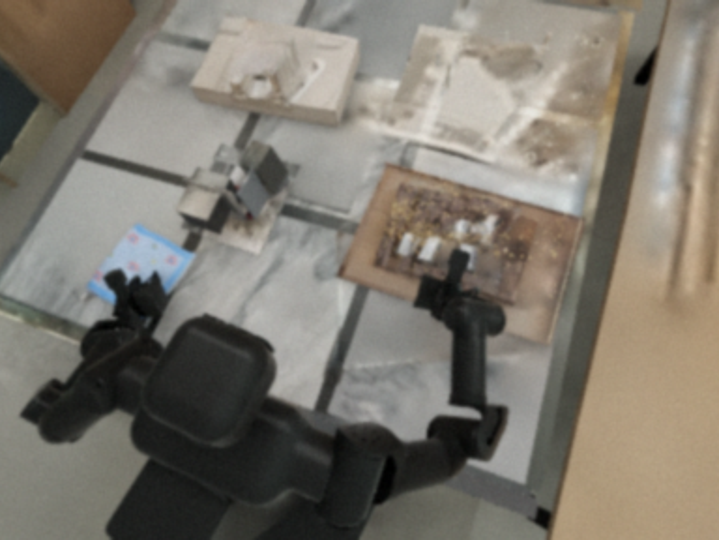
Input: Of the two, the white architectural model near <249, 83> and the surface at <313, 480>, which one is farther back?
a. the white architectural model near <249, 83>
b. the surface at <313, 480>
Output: a
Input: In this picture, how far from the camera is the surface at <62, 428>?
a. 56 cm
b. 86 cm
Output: b
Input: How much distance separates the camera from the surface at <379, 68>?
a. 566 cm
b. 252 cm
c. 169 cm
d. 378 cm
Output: c
